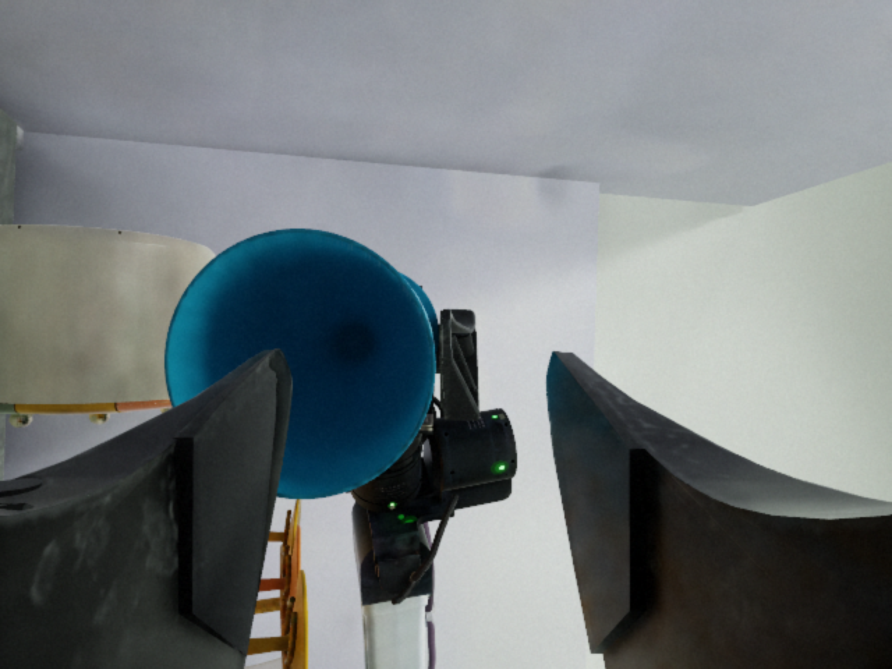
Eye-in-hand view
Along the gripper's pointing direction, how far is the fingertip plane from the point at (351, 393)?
I'd say 58 millimetres.
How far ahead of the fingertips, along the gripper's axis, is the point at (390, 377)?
Around 62 millimetres to go.
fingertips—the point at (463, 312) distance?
Something like 306 millimetres.
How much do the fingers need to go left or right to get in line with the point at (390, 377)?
About 16 millimetres to the left, I think.
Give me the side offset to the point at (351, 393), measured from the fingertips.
I'd say 34 millimetres to the left.
